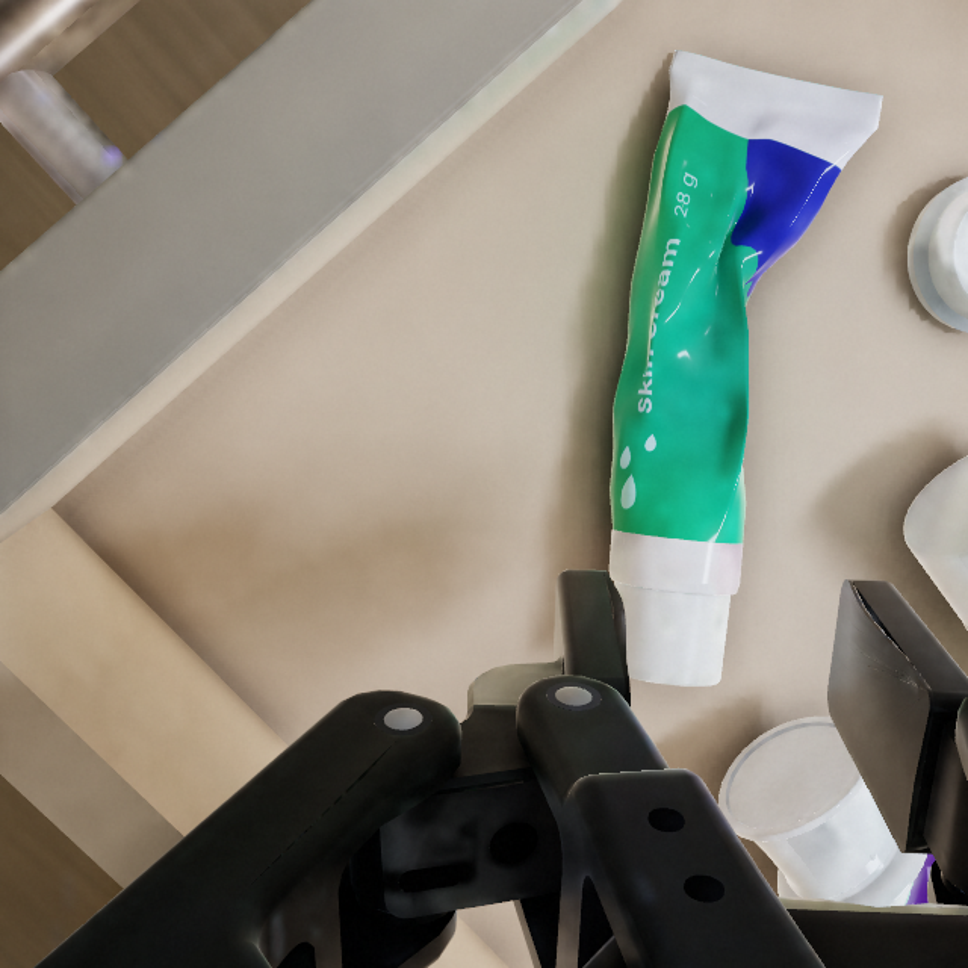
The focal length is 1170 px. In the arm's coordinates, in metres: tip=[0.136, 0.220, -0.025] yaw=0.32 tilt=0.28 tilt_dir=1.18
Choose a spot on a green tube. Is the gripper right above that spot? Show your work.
Green tube: pixel (760, 168)
Where the gripper would land: (630, 574)
Offset right in the picture ~ 0.023 m
Offset up in the picture ~ 0.076 m
Picture right, in the arm's axes = (cos(yaw), sin(yaw)) = (cos(0.32), sin(0.32)) = (0.949, 0.315)
Picture up, in the arm's axes = (-sin(yaw), cos(yaw)) = (-0.315, 0.949)
Move = offset right * picture right + offset up * picture up = 0.023 * (0.949, 0.315) + 0.076 * (-0.315, 0.949) = (-0.002, 0.079) m
New position = tip + move = (0.136, 0.220) + (-0.002, 0.079) = (0.134, 0.299) m
Distance to move = sqrt((-0.002)**2 + 0.079**2) = 0.079 m
Lined up (within 0.02 m)? 0.079 >= 0.02, so no
